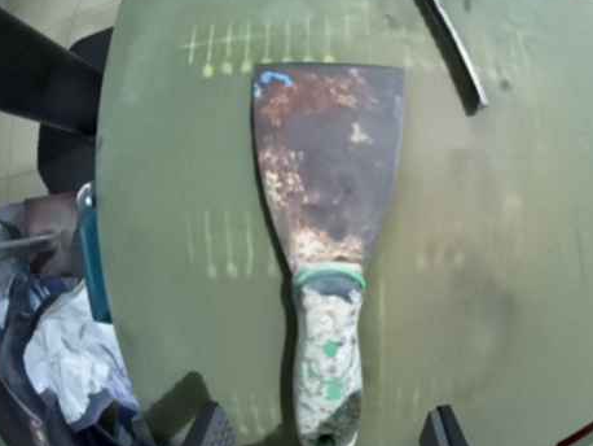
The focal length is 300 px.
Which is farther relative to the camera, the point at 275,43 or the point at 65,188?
the point at 65,188

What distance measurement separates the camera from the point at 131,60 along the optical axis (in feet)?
0.431

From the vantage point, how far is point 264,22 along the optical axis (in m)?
0.126

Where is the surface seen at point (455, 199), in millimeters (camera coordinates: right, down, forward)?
(75, -11, 128)

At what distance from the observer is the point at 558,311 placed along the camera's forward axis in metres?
0.128

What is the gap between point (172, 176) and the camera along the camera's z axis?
134 millimetres

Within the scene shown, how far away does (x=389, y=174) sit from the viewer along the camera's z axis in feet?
0.402

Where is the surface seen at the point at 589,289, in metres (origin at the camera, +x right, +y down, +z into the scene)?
(0.192, 0.049, 0.126)

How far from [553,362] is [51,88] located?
74.3cm

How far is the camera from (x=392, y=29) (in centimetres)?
12.3

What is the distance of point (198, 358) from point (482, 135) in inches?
7.28

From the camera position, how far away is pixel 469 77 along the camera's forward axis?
115 mm

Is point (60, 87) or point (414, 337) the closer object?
point (414, 337)

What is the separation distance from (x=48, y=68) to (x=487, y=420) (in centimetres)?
71.8

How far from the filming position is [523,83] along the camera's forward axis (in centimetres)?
12.0

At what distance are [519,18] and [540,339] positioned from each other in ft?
0.670
